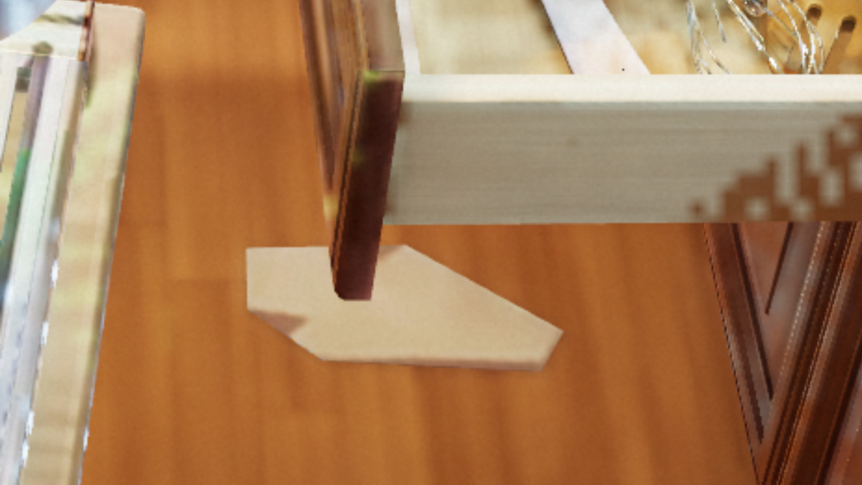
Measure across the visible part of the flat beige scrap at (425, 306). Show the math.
True span ≈ 20.9 cm
Opposite edges: (247, 297), (531, 312)
Apparent span = √((531 − 247)² + (312 − 297)²) = 284 px
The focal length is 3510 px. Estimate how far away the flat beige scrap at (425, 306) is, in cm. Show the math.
Distance = focal length × true span ÷ apparent span = 3510 × 20.9 ÷ 284 = 258.3 cm
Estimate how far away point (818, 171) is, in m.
1.659
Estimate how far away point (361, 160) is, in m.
1.581
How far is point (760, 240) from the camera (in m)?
2.358
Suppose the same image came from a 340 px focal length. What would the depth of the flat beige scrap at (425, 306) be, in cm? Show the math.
Distance = focal length × true span ÷ apparent span = 340 × 20.9 ÷ 284 = 25.0 cm
